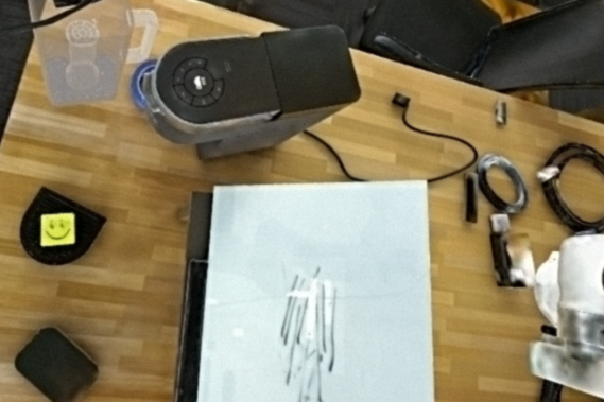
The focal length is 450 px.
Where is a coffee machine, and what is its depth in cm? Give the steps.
Position in the image: (308, 82)
Endpoints: (145, 108), (355, 70)
Apparent size = √((355 − 145)² + (108 − 70)²) = 213 px
True size ≈ 30.5 cm
Distance from the camera = focal length × true size / apparent size = 450 × 30.5 / 213 = 64.4 cm
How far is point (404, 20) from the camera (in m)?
1.451
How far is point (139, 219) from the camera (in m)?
0.815
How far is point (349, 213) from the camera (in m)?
0.534
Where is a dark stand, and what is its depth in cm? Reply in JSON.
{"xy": [200, 221], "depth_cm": 65.0}
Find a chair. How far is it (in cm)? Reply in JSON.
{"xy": [452, 23], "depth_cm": 150.9}
